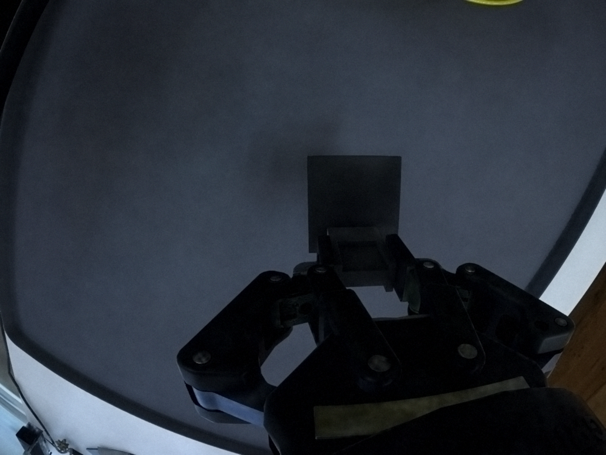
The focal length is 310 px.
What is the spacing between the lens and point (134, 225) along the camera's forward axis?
256mm

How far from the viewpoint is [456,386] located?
2.62 inches

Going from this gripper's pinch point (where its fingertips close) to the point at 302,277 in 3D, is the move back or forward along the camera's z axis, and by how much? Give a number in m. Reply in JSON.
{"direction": "back", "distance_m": 0.041}

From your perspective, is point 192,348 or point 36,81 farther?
point 36,81

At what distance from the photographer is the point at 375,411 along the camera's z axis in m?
0.062

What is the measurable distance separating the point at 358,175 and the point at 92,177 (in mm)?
237

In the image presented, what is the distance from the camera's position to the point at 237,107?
8.79 inches

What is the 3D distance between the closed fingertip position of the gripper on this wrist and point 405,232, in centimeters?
11.3

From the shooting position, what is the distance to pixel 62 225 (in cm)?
25.4

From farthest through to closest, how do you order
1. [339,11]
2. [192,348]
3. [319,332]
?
[339,11] → [319,332] → [192,348]

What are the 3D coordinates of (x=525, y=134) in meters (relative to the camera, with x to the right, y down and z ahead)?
(0.213, -0.089, 0.232)

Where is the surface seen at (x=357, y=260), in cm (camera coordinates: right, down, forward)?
(2.8, 1.7, 15.7)

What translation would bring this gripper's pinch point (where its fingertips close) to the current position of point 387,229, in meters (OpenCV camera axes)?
(0.023, -0.011, 0.020)

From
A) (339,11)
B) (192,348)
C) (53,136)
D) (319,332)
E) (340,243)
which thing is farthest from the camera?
(53,136)

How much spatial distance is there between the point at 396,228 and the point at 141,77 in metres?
0.230

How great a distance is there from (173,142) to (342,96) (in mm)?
140

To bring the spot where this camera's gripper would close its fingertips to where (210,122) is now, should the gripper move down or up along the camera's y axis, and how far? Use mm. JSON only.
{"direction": "up", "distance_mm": 95}

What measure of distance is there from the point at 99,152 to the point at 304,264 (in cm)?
22.1

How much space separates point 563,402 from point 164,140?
27.2cm

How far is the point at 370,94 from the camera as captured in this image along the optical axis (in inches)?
8.73

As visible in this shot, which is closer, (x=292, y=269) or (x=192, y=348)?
(x=192, y=348)

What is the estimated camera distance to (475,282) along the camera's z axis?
0.113 meters

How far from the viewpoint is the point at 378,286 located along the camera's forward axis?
0.286 meters

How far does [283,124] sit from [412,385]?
8.09 inches

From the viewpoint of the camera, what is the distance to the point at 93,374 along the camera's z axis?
33.7 centimetres

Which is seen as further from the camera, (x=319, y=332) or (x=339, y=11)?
(x=339, y=11)

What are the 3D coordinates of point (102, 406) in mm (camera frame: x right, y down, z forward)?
(-332, 297, 373)
